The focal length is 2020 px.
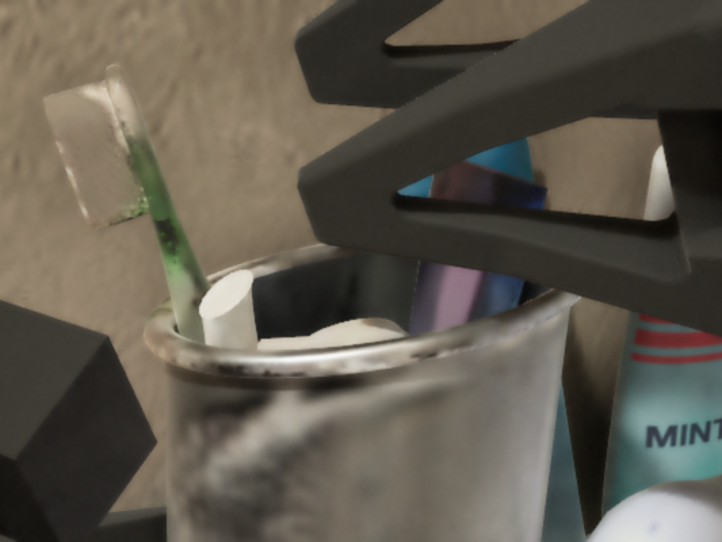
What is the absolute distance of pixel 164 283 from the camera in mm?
409

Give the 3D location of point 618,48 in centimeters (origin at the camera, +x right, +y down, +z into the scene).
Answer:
(3.8, -3.3, 29.7)

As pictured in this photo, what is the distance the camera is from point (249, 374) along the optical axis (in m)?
0.34

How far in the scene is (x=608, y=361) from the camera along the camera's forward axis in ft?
1.60

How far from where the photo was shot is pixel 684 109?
30.0cm

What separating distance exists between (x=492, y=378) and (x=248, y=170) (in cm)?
8.0

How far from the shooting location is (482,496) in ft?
1.21

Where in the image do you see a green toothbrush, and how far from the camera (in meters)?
(104, 125), 0.333 meters

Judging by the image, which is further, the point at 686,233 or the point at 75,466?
the point at 686,233

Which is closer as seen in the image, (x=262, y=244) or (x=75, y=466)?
(x=75, y=466)

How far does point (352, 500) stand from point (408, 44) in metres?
0.11

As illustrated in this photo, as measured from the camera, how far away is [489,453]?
36.4 cm

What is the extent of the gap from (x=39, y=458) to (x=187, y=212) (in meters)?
0.15

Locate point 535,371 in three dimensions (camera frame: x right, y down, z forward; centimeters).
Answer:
(3.2, 1.8, 36.7)

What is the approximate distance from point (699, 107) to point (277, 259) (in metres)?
0.12

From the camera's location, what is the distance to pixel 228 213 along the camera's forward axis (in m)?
0.41

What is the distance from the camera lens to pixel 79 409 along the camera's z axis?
26.8 cm

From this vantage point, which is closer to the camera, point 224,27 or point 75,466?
point 75,466
